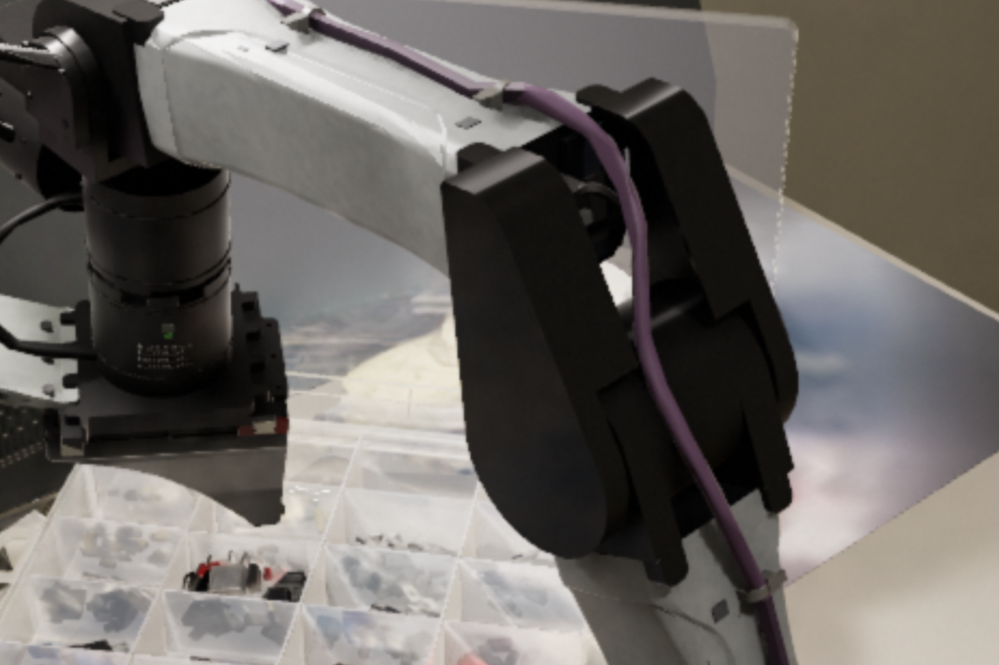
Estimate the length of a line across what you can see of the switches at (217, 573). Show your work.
Actual span ≈ 3.6 cm
Opposite edges: (187, 573), (260, 573)
Apparent span = 260 - 187 = 73 px
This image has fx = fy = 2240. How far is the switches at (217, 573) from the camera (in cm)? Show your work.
Depth = focal length * actual span / apparent span = 2240 * 3.6 / 73 = 110.5 cm
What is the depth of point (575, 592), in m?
0.734
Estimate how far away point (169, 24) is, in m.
0.779
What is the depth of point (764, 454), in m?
0.718
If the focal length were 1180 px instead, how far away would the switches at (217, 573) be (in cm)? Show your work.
Depth = focal length * actual span / apparent span = 1180 * 3.6 / 73 = 58.2 cm
